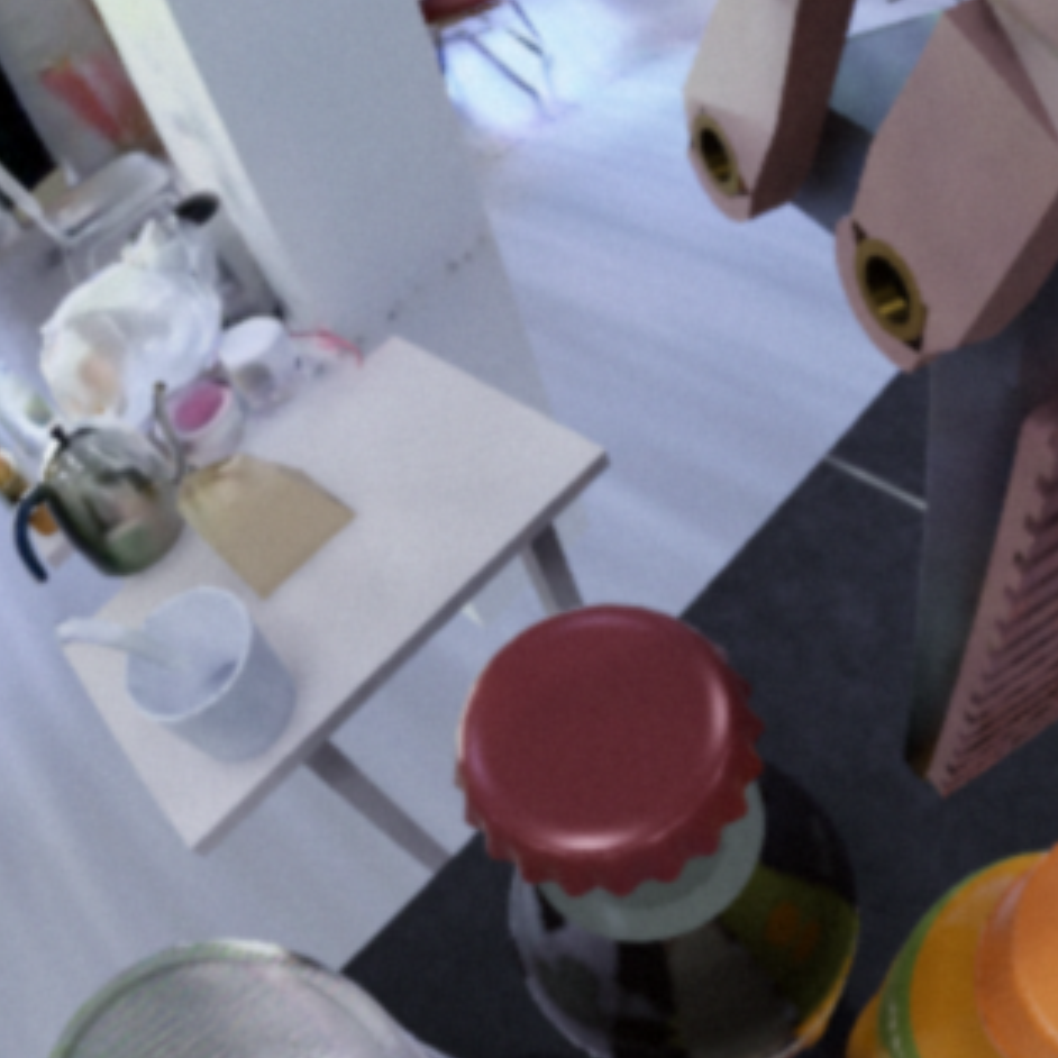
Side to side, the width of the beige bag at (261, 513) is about 5.6 inches.
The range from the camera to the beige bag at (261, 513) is 36.0 inches.
